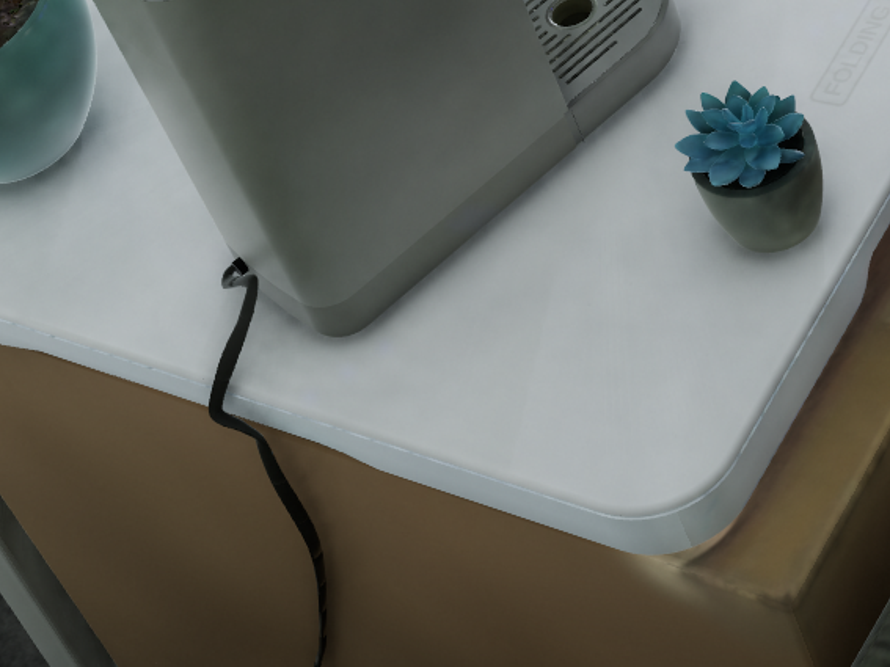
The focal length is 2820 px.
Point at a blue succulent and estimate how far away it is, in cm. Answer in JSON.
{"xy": [766, 153], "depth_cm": 133.7}
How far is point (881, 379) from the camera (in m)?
1.357
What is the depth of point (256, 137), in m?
1.352
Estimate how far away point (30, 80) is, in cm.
156.1
